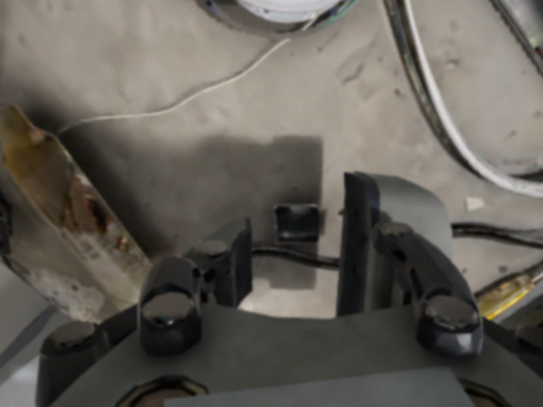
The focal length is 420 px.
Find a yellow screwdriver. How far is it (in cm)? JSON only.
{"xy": [495, 298], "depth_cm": 16.6}
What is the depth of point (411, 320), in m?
0.072
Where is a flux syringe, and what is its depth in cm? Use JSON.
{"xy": [83, 236], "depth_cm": 14.3}
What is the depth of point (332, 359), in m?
0.063
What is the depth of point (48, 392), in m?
0.065
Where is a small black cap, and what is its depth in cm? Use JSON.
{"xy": [300, 228], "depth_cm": 14.9}
